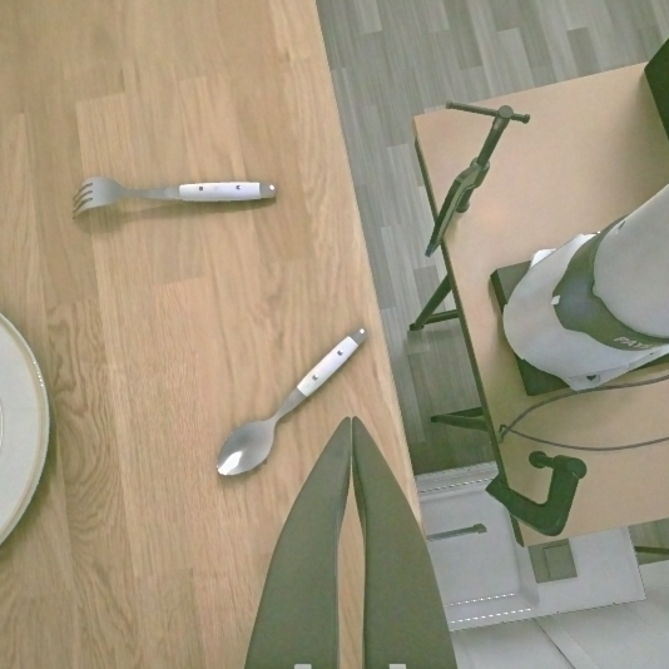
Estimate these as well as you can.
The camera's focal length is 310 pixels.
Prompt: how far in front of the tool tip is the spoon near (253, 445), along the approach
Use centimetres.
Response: 8.5

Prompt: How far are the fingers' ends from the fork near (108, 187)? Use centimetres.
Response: 31.0

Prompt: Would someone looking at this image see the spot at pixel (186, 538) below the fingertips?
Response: yes

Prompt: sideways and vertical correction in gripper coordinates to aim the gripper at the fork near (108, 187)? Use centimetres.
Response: left 21.2, then up 11.0

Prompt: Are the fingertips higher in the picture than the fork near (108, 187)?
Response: no

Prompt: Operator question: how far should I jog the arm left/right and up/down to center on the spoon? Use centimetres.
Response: left 8.4, then down 8.4

